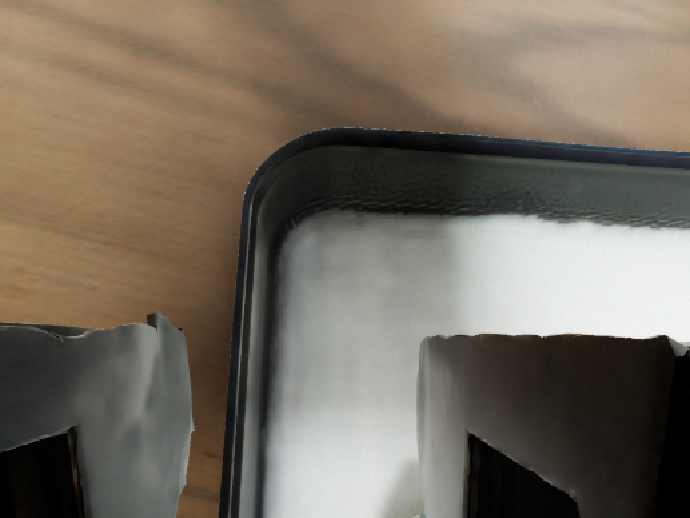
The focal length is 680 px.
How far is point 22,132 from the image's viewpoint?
198 mm

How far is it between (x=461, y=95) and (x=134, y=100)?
105mm

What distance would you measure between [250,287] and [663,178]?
10.6cm

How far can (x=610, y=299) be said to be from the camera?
6.82 inches

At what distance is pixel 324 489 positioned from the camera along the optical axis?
14.3cm

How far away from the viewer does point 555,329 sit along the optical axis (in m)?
0.167

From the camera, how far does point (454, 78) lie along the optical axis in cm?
22.9

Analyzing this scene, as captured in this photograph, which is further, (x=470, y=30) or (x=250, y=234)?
(x=470, y=30)

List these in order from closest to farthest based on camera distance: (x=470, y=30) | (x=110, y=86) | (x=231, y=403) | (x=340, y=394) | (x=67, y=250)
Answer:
1. (x=231, y=403)
2. (x=340, y=394)
3. (x=67, y=250)
4. (x=110, y=86)
5. (x=470, y=30)

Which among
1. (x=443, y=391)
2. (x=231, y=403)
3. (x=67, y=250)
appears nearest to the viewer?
(x=443, y=391)

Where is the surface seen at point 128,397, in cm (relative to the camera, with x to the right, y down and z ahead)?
(-2.2, 1.4, 6.8)

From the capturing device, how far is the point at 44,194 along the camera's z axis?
0.622 ft

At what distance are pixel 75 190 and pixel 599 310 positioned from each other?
0.145 metres

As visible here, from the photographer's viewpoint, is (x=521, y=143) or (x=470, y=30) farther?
(x=470, y=30)

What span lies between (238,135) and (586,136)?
0.114m

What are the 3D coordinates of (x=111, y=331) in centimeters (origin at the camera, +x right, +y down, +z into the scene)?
(-2.2, 0.7, 6.4)

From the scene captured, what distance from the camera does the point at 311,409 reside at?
151 mm

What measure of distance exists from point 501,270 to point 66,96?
0.139 meters

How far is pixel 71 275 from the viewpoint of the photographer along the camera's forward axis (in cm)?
17.9

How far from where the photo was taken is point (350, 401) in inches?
6.01

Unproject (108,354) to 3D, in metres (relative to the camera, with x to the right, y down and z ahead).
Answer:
(-0.022, 0.009, 0.063)

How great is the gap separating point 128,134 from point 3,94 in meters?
0.040

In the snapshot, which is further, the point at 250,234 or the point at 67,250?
the point at 67,250
